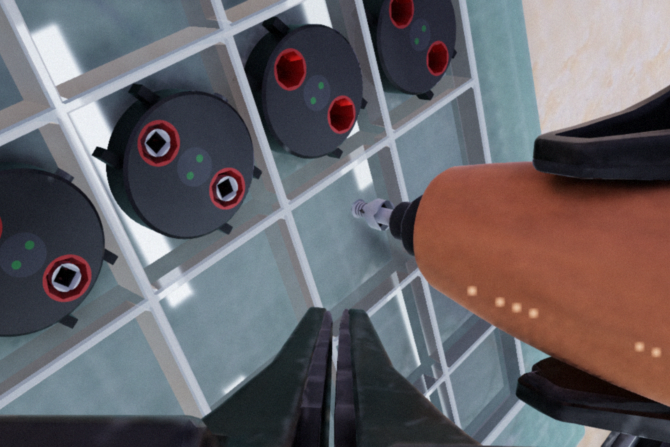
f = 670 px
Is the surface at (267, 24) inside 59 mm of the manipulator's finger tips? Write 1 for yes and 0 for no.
0

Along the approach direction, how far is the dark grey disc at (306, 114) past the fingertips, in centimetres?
~9 cm

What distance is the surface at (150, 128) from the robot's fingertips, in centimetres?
~8 cm

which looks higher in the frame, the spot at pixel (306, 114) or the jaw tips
The spot at pixel (306, 114)

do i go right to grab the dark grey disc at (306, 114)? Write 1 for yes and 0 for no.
0

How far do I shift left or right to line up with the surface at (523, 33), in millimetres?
Right 89 mm

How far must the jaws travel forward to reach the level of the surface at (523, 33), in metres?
~0.20 m

